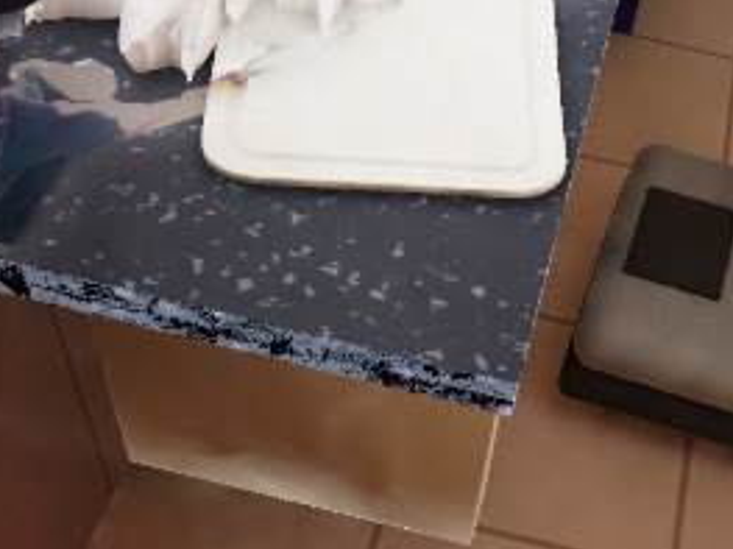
[request] Would you say the spot at [277, 101] sits under 1 ft away from the camera?
[reply] Nope
[request] What's the z-distance of the white cutting board at [477, 32] from the camera?
[reply] Approx. 2.4 ft
[request] For this image, determine the depth of the spot at [586, 469].
[reply] Approx. 5.1 ft
[request] camera-to-spot at [645, 486] minus camera-to-spot at [472, 472]?
[reply] Approx. 0.7 ft
[request] What's the camera depth reading for the spot at [519, 101]?
[reply] Approx. 2.2 ft
[request] dist the white cutting board at [477, 32] to the spot at [160, 547]?
[reply] Approx. 3.2 ft
[request] Estimate how far the spot at [589, 494] lies from the spot at [472, 472] in the physical scene.
[reply] Approx. 0.9 ft
